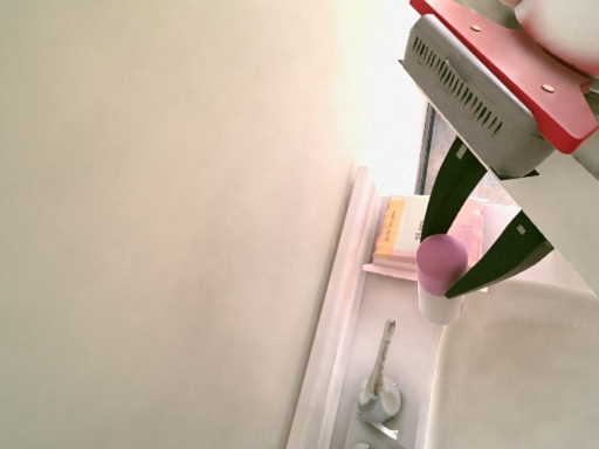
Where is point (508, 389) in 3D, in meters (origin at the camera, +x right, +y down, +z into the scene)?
(0.249, 0.197, 0.472)

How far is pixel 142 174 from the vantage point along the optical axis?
0.162m

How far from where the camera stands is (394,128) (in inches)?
31.43

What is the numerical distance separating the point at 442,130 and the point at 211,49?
1.647 meters

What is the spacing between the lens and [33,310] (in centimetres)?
12.4

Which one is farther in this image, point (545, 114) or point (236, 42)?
point (236, 42)

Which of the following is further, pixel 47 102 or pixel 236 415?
pixel 236 415

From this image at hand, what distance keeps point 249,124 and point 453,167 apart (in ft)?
0.439

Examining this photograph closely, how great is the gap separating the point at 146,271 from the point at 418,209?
362mm

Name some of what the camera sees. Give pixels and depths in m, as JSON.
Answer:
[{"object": "faucet handle", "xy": [371, 392], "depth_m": 0.346}]

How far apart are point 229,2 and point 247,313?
185mm

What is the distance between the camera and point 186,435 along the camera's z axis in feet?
0.689

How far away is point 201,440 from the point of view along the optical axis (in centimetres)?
22.5

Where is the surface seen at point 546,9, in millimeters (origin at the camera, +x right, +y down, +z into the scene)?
(92, -80, 147)

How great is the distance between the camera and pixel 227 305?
0.778ft

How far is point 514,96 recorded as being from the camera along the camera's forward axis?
5.46 inches

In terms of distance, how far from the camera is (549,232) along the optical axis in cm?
19.4

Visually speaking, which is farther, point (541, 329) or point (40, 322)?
point (541, 329)
